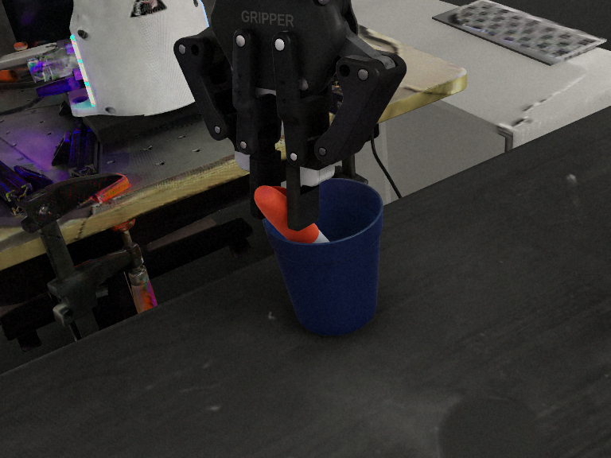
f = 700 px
the checkered pattern board seen at (503, 30) z-depth	48.5 inches
farther from camera (point (125, 373) vs point (151, 64))	point (151, 64)
point (328, 93) distance from lens	14.5 inches
closest between point (217, 227) and point (524, 378)	point (524, 378)
point (384, 243) depth estimate	21.0 inches
measured depth of point (36, 161)	29.8 inches
distance from the checkered pattern board seen at (503, 30) to point (328, 93)	38.1 inches
